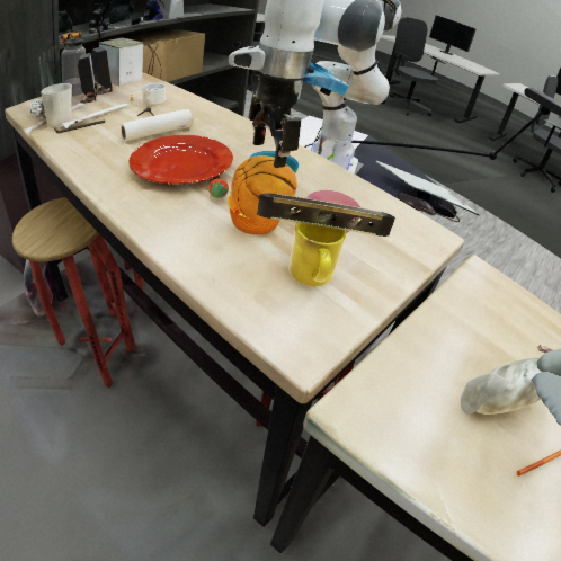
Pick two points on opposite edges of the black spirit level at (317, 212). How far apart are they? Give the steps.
True size ≈ 23.1 cm
Edge pixels: (258, 203), (393, 225)
Size in the image = √((393 − 258)² + (225 − 203)²) = 137 px
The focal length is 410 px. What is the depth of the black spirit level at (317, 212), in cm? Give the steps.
Depth = focal length × true size / size in the image = 410 × 23.1 / 137 = 69.1 cm
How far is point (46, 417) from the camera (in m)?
1.32
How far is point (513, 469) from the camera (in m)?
0.56
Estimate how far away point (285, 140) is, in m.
0.63
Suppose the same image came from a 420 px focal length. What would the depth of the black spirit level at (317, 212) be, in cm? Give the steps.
Depth = focal length × true size / size in the image = 420 × 23.1 / 137 = 70.8 cm
